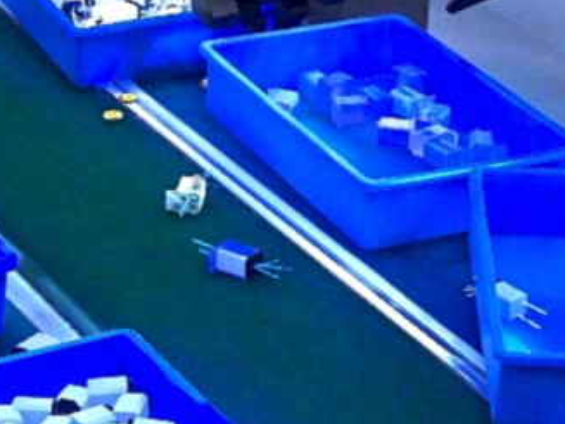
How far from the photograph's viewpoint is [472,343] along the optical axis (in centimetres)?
266.4

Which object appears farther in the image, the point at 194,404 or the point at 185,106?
the point at 185,106

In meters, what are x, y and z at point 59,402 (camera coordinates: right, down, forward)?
(-0.206, 0.176, 2.424)

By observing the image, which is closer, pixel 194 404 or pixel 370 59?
pixel 194 404

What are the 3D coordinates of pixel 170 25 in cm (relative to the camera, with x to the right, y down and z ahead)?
(-13.8, -22.9, 321.2)

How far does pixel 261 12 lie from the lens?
3.26 meters

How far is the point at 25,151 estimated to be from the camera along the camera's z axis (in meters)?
3.04

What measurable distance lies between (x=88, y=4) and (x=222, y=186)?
0.44 metres

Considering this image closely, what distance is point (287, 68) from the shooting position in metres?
3.19

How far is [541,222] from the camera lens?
9.400ft

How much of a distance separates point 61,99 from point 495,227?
23.86 inches

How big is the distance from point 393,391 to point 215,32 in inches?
31.42

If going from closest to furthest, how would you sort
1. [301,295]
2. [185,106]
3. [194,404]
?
1. [194,404]
2. [301,295]
3. [185,106]

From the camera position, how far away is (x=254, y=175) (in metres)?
3.00

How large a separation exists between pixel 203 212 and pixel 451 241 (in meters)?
0.28

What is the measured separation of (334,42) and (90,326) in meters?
0.68

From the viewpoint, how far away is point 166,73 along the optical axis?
10.624ft

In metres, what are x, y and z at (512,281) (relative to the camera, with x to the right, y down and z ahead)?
(0.243, 0.073, 2.783)

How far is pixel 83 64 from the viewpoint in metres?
3.18

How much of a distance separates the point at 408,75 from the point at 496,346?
29.18 inches

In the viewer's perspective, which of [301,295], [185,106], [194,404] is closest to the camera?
[194,404]

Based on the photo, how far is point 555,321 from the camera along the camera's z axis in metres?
2.71
